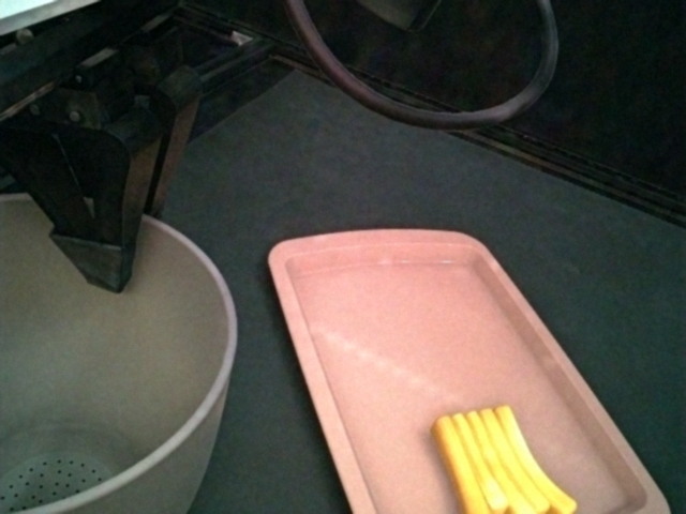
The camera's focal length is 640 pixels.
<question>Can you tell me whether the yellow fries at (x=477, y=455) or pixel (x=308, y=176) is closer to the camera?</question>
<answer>The yellow fries at (x=477, y=455)</answer>
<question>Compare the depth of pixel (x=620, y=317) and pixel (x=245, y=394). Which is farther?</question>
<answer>Pixel (x=620, y=317)</answer>
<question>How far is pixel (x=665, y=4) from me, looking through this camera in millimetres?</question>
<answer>482 millimeters</answer>
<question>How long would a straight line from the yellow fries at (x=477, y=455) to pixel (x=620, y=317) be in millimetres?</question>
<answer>176 millimeters</answer>
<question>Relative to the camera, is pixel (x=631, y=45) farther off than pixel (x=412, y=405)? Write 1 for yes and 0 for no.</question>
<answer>1</answer>
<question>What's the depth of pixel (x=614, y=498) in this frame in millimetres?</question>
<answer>305 millimeters</answer>
